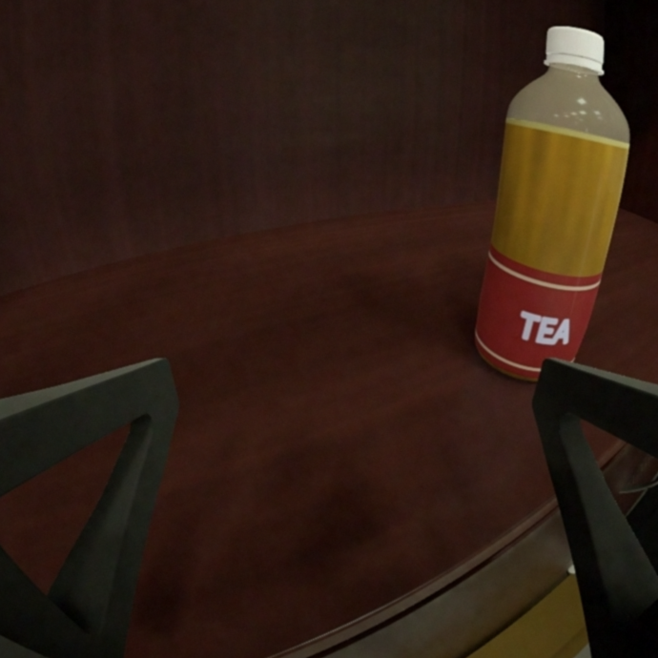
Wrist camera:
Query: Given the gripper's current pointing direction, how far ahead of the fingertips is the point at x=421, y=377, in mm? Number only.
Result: 109
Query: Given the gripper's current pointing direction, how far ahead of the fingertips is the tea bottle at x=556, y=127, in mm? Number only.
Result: 92
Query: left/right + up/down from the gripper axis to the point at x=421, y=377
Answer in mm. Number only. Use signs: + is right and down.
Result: 39, 70
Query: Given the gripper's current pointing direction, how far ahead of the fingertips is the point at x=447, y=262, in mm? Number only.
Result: 272
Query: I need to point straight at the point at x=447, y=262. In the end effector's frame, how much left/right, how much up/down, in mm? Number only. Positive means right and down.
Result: 90, 55
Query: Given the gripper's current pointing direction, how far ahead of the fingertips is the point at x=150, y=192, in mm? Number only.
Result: 304
